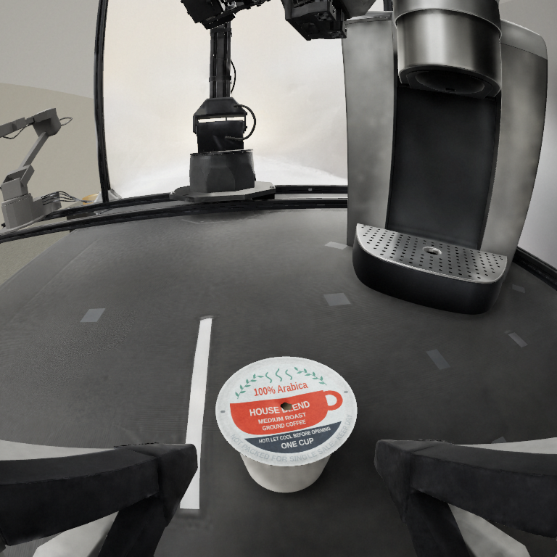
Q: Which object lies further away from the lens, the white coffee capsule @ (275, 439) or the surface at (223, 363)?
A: The surface at (223, 363) is further away.
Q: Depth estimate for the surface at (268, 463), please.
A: Looks like 73 millimetres.
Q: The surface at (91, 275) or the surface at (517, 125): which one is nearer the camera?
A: the surface at (517, 125)
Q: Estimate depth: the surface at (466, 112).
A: The depth is 222 millimetres.
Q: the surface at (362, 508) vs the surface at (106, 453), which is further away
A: My answer is the surface at (362, 508).
